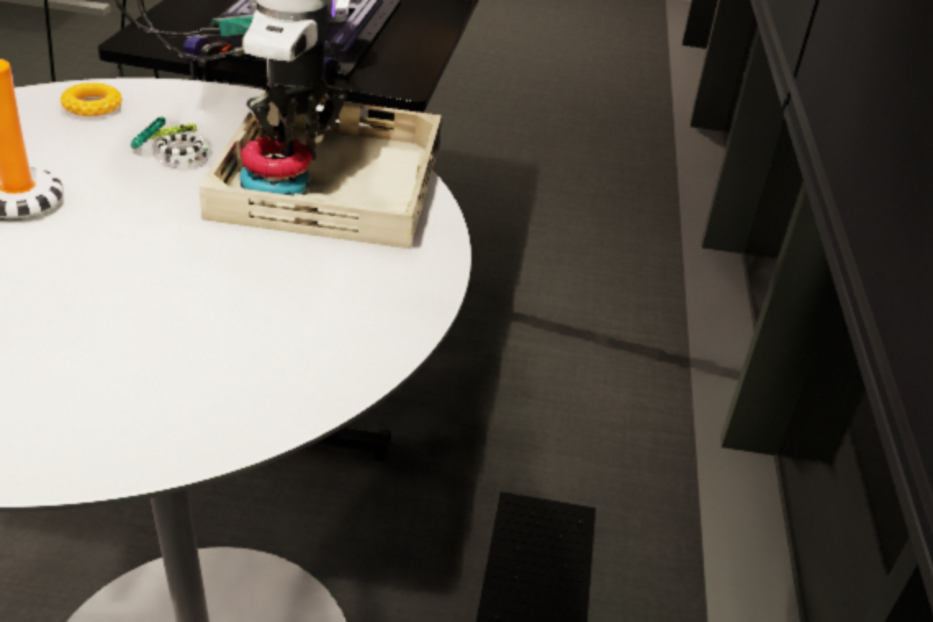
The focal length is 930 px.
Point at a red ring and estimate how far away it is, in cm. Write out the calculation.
Position in the image: (288, 166)
Endpoints: (240, 156), (310, 160)
Size in the image = √((310 − 240)² + (160 − 156)²) = 70 px
True size ≈ 9.4 cm
Depth = focal length × true size ÷ size in the image = 930 × 9.4 ÷ 70 = 124.9 cm
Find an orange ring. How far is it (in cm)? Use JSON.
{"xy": [69, 94], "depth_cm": 143.1}
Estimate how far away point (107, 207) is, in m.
1.246
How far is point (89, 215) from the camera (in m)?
1.226
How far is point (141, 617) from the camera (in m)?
1.909
